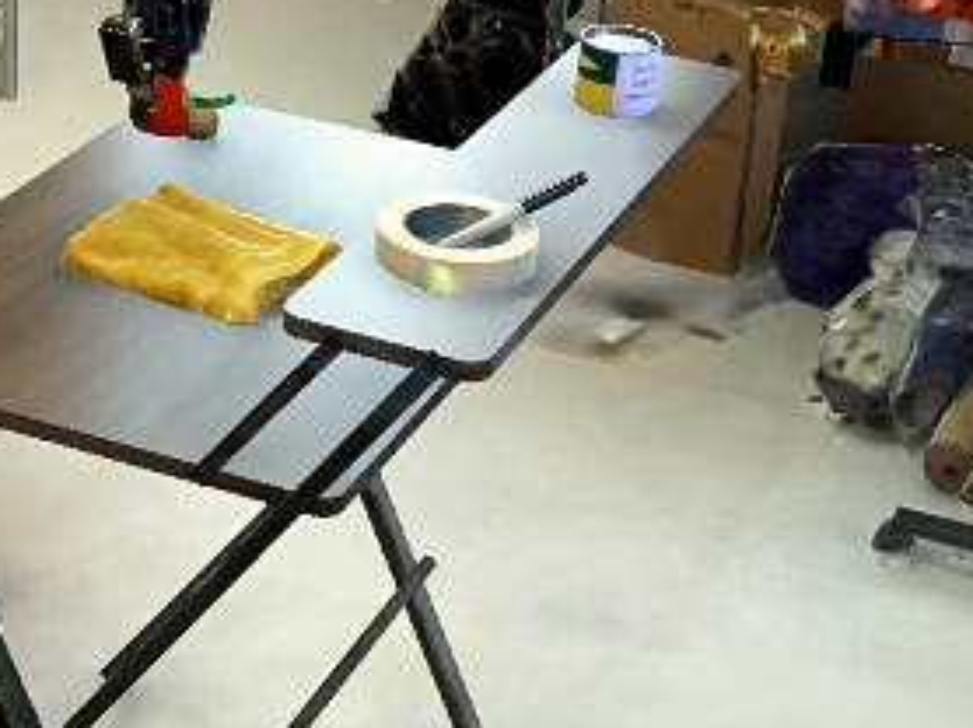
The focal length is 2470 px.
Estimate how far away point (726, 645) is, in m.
2.788
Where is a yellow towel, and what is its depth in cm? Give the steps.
Location: (201, 271)
Endpoints: (95, 220), (293, 287)
Size in pixels = sqrt((293 - 95)^2 + (287 - 220)^2) = 209 px
Actual size ≈ 16.8 cm
Distance from the camera = focal length * actual size / size in pixels = 2470 * 16.8 / 209 = 198.5 cm
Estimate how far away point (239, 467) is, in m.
1.685
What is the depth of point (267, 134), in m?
2.243
